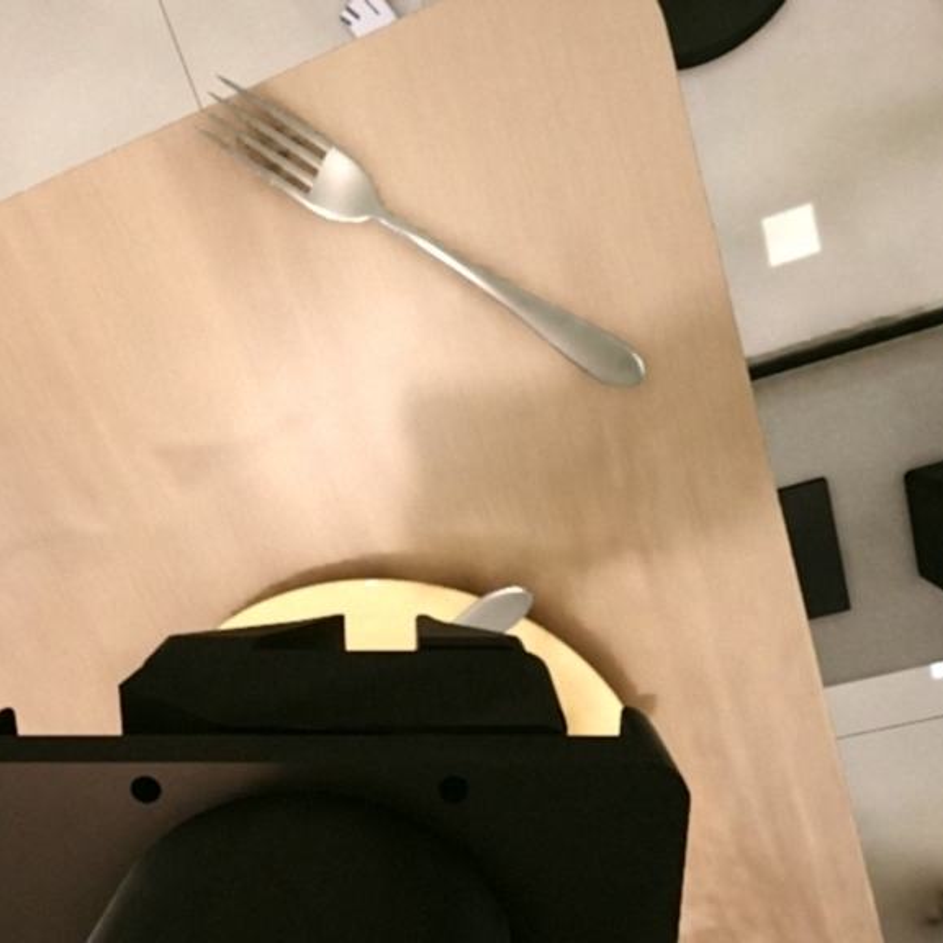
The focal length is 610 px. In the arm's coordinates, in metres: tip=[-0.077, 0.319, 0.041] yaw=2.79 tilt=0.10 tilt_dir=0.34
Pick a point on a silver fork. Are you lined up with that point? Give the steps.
Silver fork: at (339, 189)
Spot straight below the gripper: (412, 544)
Gap right in the picture ≈ -0.025 m
Gap up in the picture ≈ 0.137 m
Picture right, in the arm's axes = (cos(yaw), sin(yaw)) = (cos(2.79), sin(2.79)) = (-0.939, 0.344)
Picture up, in the arm's axes = (-sin(yaw), cos(yaw)) = (-0.344, -0.939)
Move = gap right × picture right + gap up × picture up = -0.025 × (-0.939, 0.344) + 0.137 × (-0.344, -0.939) = (-0.024, -0.137) m
Goal = tip + move = (-0.077, 0.319) + (-0.024, -0.137) = (-0.101, 0.182) m
Distance to move = √((-0.024)² + (-0.137)²) = 0.139 m
Lined up (within 0.02 m)? 0.139 ≥ 0.02, so no
